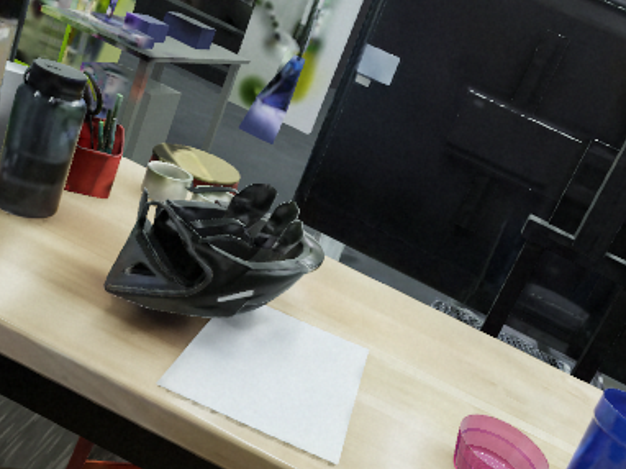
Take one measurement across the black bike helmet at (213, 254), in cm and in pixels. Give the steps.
Physical size ~ 17.2 cm
Edge pixels: (210, 187), (216, 317)
Size in pixels = sqrt((216 - 210)**2 + (317 - 187)**2) = 130 px
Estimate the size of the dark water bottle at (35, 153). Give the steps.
Physical size ~ 21.7 cm
Edge pixels: (18, 216), (62, 63)
Size in pixels = sqrt((62 - 18)**2 + (216 - 63)**2) = 159 px
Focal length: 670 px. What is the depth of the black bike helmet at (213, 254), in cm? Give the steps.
Depth = focal length * physical size / size in pixels = 670 * 17.2 / 130 = 88.6 cm
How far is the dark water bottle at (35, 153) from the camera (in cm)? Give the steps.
Depth = focal length * physical size / size in pixels = 670 * 21.7 / 159 = 91.4 cm
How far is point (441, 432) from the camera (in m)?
0.883
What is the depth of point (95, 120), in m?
1.105
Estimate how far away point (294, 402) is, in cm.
80.2
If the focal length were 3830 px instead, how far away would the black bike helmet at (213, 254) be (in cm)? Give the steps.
Depth = focal length * physical size / size in pixels = 3830 * 17.2 / 130 = 506.7 cm
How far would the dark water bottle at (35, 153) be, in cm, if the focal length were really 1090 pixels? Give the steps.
Depth = focal length * physical size / size in pixels = 1090 * 21.7 / 159 = 148.8 cm
